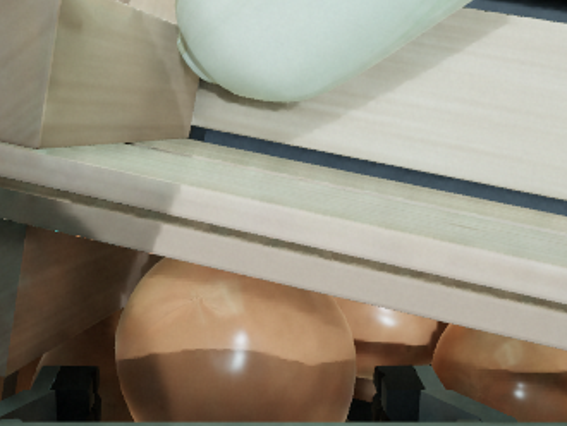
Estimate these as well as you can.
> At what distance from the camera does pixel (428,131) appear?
275mm
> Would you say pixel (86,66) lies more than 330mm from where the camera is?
no
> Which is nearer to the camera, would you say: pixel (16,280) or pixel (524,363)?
pixel (16,280)
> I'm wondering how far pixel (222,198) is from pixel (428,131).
131mm
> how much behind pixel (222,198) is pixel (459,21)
108mm
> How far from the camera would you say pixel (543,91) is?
268mm
